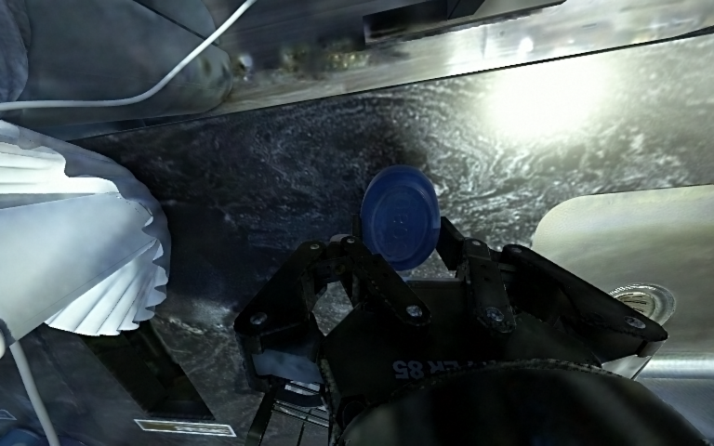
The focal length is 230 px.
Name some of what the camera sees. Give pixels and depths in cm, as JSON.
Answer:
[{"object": "black sponge holder", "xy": [297, 400], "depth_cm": 20.4}, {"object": "white cable", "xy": [47, 103], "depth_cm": 29.4}]

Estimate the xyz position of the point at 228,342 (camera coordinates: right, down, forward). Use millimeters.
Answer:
(-156, 145, 275)

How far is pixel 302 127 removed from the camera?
16.5cm

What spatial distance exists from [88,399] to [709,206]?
955 mm

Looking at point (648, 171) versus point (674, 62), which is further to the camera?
point (648, 171)

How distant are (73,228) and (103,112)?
65.2 centimetres

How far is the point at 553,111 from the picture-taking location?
14.5cm

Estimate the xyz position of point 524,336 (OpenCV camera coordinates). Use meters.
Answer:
(0.053, 0.036, 0.072)

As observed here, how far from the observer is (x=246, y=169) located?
183 millimetres

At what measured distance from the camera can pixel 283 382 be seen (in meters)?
0.08

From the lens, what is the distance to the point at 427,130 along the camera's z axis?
15.7cm

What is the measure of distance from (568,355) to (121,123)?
1423mm

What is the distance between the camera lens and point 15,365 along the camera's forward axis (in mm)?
354

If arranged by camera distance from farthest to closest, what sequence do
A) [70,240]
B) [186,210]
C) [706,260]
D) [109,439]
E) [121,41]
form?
[121,41] > [109,439] > [706,260] > [186,210] > [70,240]

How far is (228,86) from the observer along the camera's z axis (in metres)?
0.90

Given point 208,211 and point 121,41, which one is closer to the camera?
point 208,211

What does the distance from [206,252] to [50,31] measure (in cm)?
52.9

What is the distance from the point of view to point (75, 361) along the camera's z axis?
1.085 feet
